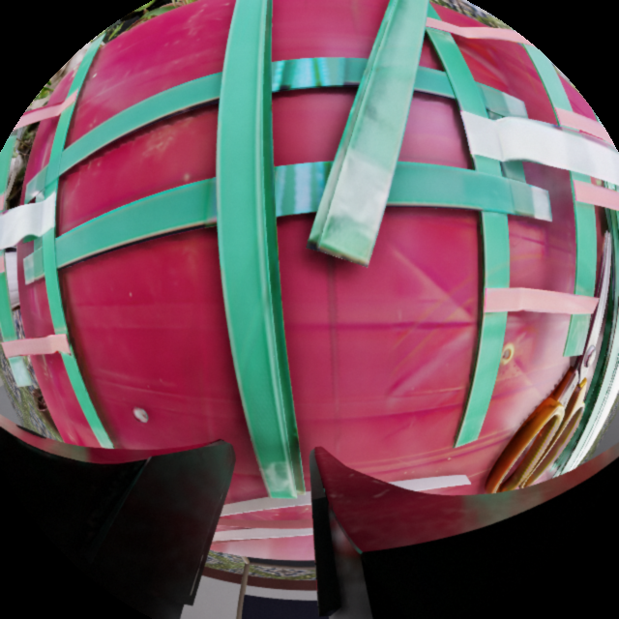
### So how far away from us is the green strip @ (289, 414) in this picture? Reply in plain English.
Around 8.5cm.

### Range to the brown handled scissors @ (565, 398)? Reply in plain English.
Depth: 8.6cm.

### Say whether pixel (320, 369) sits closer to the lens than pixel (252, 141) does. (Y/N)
N.

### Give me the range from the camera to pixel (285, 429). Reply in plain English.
8.4cm or so.

